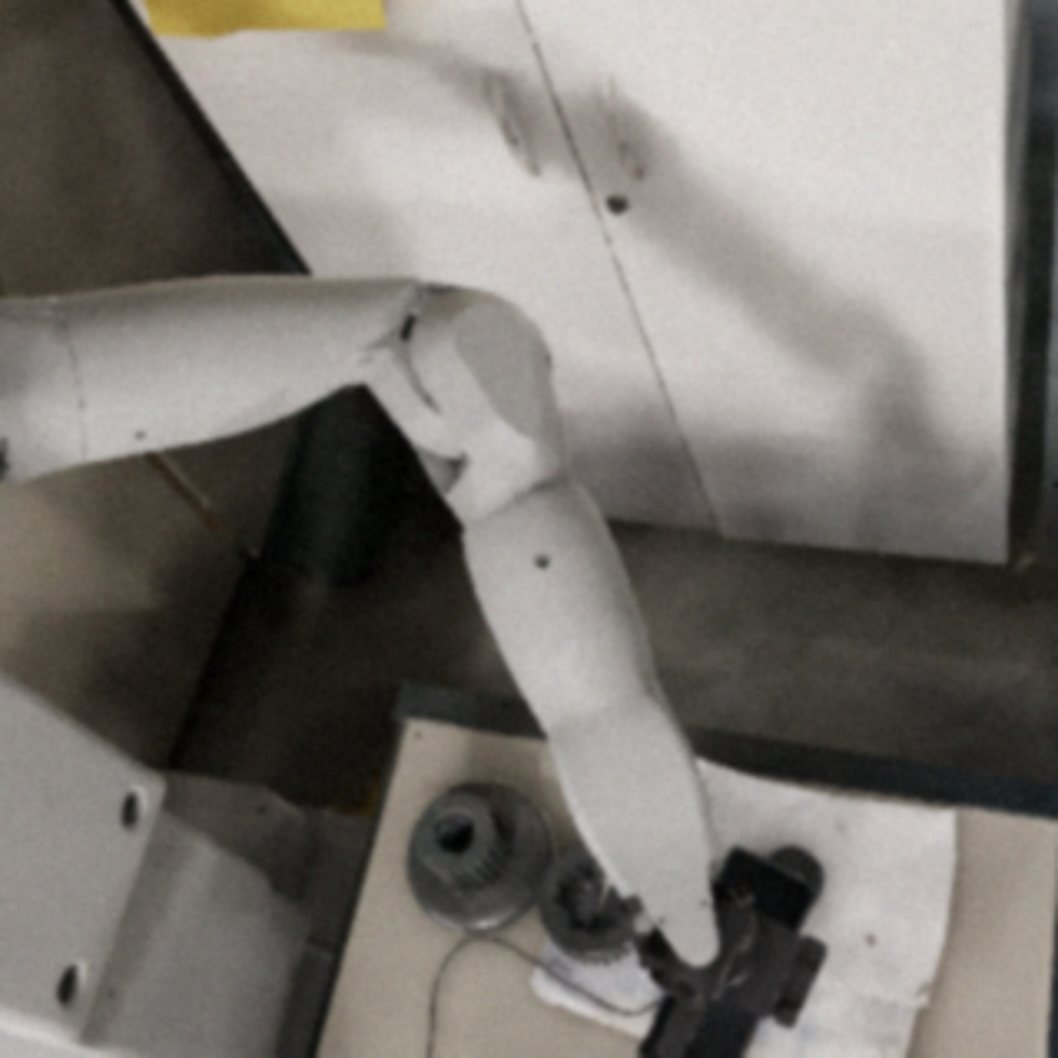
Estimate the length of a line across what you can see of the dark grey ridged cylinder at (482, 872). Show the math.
Physical size: about 13.2 cm
Opposite edges: (482, 779), (482, 935)
Apparent size = 935 - 779 = 156 px
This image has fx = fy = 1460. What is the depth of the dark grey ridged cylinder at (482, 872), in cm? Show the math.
Depth = focal length * physical size / apparent size = 1460 * 13.2 / 156 = 123.5 cm
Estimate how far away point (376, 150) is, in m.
1.502
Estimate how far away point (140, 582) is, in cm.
204.9
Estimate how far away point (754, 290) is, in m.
1.557
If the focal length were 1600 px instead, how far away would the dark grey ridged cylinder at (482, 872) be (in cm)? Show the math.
Depth = focal length * physical size / apparent size = 1600 * 13.2 / 156 = 135.4 cm
